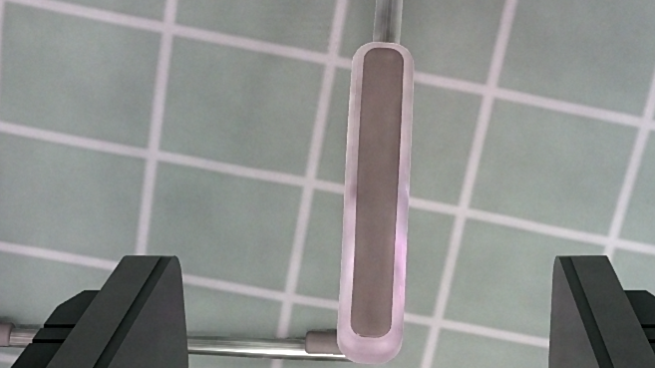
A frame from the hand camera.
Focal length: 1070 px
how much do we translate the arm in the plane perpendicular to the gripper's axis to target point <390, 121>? 0.2 centimeters right, 0.7 centimeters up.
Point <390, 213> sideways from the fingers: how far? 0.2 centimeters right.
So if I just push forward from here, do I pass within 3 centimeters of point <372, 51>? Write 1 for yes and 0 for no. 1
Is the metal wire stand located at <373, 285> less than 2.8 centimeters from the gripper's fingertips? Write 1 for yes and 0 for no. 0
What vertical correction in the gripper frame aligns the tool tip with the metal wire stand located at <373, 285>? 1.8 centimeters down.
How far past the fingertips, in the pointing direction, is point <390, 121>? 8.3 centimeters.
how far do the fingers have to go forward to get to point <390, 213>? 6.7 centimeters.
